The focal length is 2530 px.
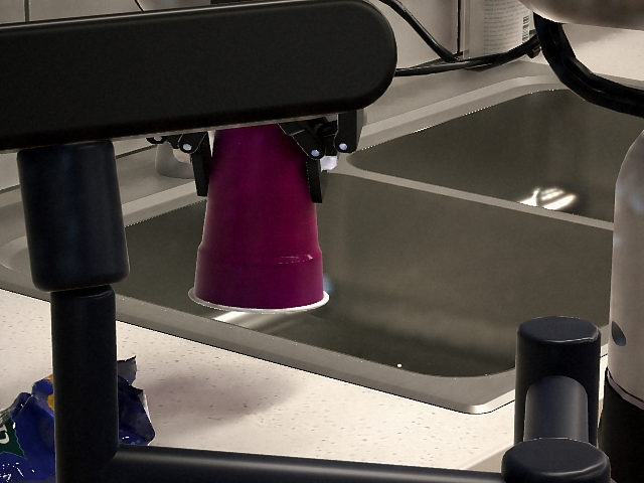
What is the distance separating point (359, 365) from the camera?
64.95 inches

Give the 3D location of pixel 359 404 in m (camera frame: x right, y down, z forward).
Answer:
(0.024, 0.103, 1.595)

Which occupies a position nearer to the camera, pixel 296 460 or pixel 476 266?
pixel 296 460

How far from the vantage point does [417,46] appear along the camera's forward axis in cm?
247.2

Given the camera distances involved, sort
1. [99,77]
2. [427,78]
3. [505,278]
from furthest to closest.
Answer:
[427,78]
[505,278]
[99,77]

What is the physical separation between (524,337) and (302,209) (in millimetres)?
829

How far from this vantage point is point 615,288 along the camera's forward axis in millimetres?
919

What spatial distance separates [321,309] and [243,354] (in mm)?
463

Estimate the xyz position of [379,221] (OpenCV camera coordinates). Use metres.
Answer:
(0.048, -0.016, 2.110)

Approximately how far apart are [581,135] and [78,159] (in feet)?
6.061

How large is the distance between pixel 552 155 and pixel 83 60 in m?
1.847

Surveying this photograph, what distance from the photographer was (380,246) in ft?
6.935

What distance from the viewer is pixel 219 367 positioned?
1.657 m

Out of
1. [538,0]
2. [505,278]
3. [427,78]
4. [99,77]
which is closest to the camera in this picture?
[99,77]

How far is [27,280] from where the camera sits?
1819mm

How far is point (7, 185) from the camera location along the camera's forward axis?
2052 mm

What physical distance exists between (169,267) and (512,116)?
490 mm

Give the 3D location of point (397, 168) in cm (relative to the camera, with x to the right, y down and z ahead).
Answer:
(6.8, -6.5, 224.8)

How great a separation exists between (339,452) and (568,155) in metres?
0.967

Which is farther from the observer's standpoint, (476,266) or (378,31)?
(476,266)

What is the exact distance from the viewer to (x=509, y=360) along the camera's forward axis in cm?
203.0

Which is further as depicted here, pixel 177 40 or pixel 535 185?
pixel 535 185

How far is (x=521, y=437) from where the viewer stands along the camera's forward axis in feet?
2.447
